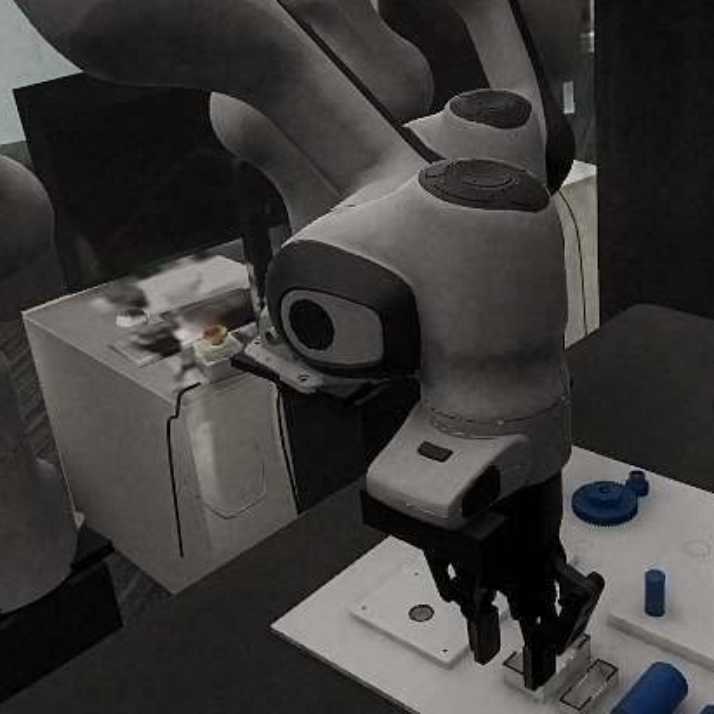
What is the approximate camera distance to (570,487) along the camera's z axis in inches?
43.20

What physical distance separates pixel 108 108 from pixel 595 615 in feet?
4.282

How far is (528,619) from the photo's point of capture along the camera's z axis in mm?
697

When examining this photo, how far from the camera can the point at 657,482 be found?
1089 mm

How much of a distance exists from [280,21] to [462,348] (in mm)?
244

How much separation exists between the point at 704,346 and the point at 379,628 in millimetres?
620

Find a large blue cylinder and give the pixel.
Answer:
(654,704)

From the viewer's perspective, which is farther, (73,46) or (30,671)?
(30,671)

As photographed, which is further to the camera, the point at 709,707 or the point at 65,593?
the point at 65,593

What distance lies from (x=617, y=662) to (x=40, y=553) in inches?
20.70

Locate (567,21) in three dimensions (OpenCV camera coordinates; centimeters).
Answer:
(50.8, -81.0, 265.6)

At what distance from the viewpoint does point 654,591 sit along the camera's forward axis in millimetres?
887

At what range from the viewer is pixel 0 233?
928 mm

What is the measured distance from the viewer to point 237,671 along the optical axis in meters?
0.928

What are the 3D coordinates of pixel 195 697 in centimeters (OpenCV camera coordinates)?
(-13.0, 27.5, 90.6)

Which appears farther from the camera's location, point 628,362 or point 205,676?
point 628,362

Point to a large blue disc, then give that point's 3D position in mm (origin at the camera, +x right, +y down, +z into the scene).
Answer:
(615, 501), at (244, 136, 1039)

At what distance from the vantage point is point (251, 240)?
6.203 feet

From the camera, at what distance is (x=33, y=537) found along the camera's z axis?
1.029 m
